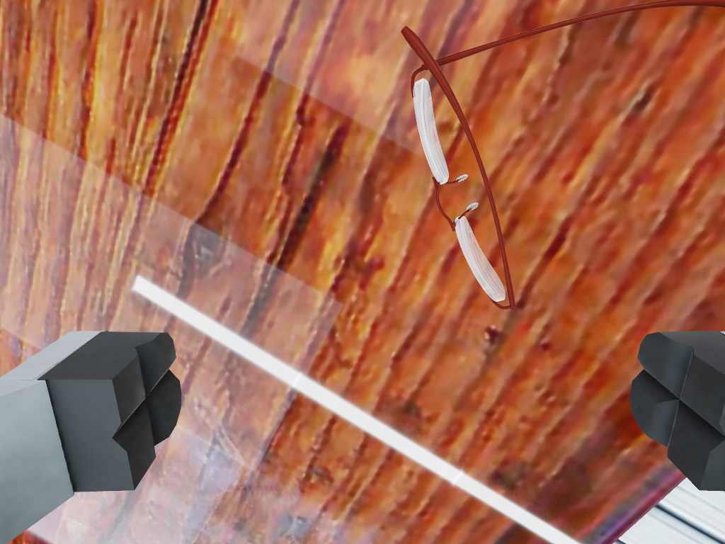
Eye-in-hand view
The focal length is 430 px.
nearer item, the spot at pixel 122,136 vs the spot at pixel 598,23 ... spot at pixel 598,23
distance from the spot at pixel 231,74 to the glasses near 494,285 (cm) ... 18.1
the spot at pixel 590,28 / the spot at pixel 448,343 distance (cm) ... 17.3
the glasses near 494,285 camera depth (cm) ... 22.5
the spot at pixel 231,74 distance from lens (cm) ... 23.2
the spot at pixel 114,319 camera distance (cm) ... 31.1
nearer to lens (the spot at pixel 448,343 / the spot at pixel 590,28) ... spot at pixel 590,28
distance from camera to the spot at pixel 181,474 (cm) ... 35.3
